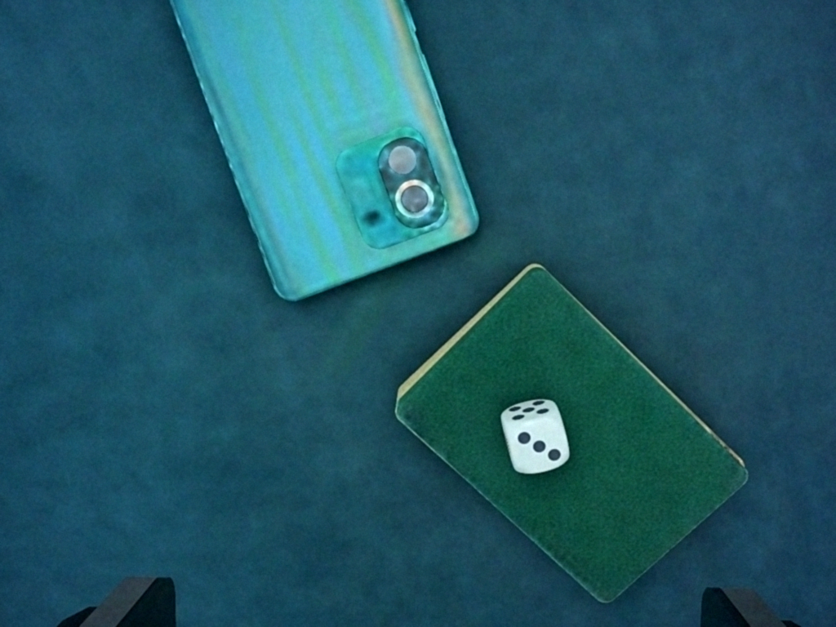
Query: Is the separation between the light blue smartphone and the tool tip below 9 centimeters? (yes/no)
Result: No
Query: distance from fingertips to the spot at pixel (54, 455)?
Result: 21 centimeters from the fingertips.
Query: how far in front of the tool tip is the green sponge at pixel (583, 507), along the approach
Result: Around 14 centimeters forward.
Query: Looking at the fingertips, which is closer: the white die or the spot at pixel (326, 531)?
Result: Looks like the white die.
Query: Is it a move to the right to line the TCP up with the green sponge? (yes/no)
Result: Yes
Query: How far must the jaws travel forward to reach the level of the spot at pixel (273, 596)?
Result: Still 17 centimeters.
Query: For the spot at pixel (273, 596), what's the left/right correction for the gripper?
Result: From here, 6 centimeters to the left.
